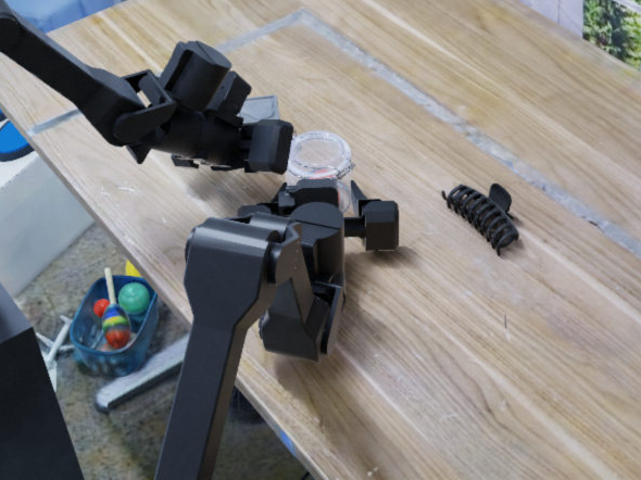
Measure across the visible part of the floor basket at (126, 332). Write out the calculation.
Physical size ≈ 22.3 cm
Edges: (92, 370), (138, 277)
Size in the image = √((138 − 92)² + (370 − 277)²) = 104 px
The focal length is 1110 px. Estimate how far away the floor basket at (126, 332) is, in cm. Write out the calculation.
Distance from the camera = focal length × physical size / size in the image = 1110 × 22.3 / 104 = 238.0 cm
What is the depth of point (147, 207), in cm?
141.3
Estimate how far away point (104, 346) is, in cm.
230.1
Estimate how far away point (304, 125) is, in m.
1.511
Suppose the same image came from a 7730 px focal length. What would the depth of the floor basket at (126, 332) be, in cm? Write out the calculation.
Distance from the camera = focal length × physical size / size in the image = 7730 × 22.3 / 104 = 1657.5 cm
